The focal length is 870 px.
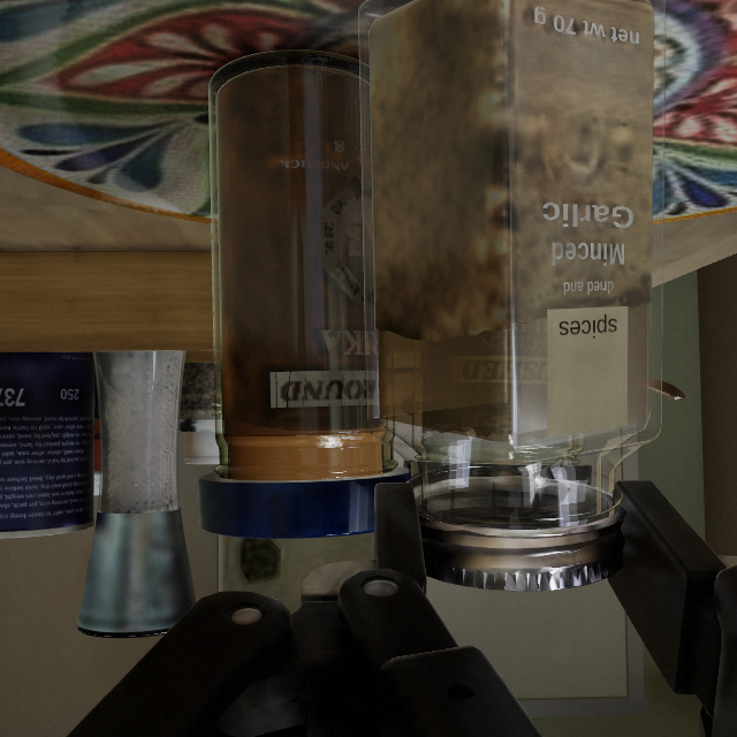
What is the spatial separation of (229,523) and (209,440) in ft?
1.43

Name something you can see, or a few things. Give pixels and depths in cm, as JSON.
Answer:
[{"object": "salt grinder", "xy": [122, 393], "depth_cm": 46.4}]

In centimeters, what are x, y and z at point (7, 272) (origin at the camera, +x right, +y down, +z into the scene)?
(-18.5, -4.9, 44.6)

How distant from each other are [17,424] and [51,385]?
27mm

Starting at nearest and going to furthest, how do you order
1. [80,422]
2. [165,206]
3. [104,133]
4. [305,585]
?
[305,585], [104,133], [165,206], [80,422]

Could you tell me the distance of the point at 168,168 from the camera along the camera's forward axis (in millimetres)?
255

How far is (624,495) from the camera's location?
0.16 meters

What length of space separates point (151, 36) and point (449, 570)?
123 millimetres

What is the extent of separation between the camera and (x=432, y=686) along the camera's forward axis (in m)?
0.09

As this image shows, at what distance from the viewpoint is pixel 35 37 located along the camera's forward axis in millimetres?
164

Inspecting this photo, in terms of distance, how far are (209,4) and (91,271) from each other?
0.30 metres

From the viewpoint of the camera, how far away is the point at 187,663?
4.07 inches

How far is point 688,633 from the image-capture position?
131mm

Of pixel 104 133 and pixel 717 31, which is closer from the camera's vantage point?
pixel 717 31

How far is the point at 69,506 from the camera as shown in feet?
1.55

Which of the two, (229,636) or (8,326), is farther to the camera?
(8,326)

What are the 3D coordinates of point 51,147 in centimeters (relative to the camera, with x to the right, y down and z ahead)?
(-8.2, -5.7, 22.5)

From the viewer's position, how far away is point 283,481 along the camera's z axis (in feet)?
0.59
